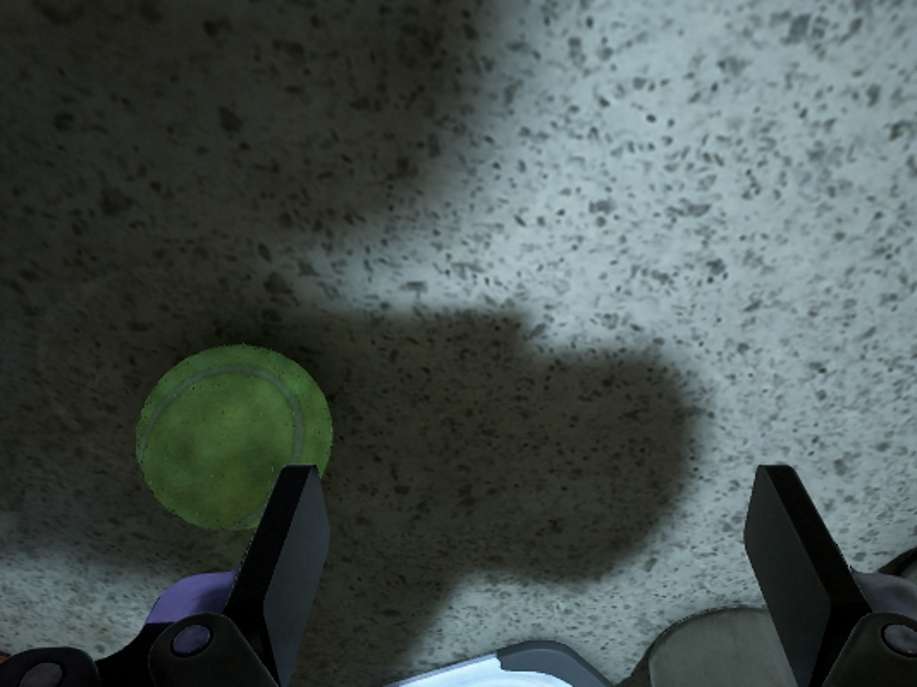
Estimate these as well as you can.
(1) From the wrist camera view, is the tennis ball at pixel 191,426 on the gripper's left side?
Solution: yes
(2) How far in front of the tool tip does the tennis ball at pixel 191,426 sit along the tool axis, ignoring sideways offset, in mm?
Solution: 62 mm or so.
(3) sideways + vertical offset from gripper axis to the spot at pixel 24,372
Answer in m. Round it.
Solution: Move 0.20 m left and 0.05 m down.
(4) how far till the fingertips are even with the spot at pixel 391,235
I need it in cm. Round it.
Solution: 11 cm or so.
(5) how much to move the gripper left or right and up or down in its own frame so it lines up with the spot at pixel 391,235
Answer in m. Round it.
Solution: It's 0.05 m left and 0.01 m up in the gripper's frame.
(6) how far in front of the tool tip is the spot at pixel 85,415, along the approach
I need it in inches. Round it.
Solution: About 5 in, forward only.
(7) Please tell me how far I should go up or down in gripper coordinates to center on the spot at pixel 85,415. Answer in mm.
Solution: Go 71 mm down.
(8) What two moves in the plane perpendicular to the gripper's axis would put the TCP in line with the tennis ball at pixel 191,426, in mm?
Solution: Go 106 mm left and 34 mm down.
